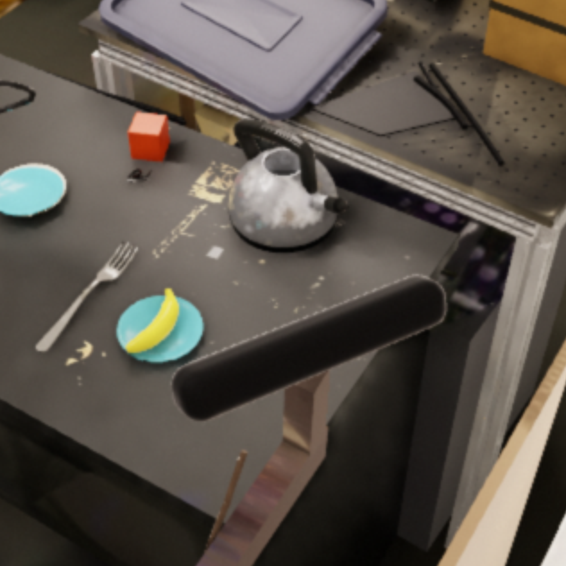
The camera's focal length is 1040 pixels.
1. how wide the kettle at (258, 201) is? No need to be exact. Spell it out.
Thirteen centimetres
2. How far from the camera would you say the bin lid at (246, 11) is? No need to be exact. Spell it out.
One hundred forty-four centimetres
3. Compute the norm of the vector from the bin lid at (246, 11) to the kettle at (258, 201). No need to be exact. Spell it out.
Thirty-three centimetres
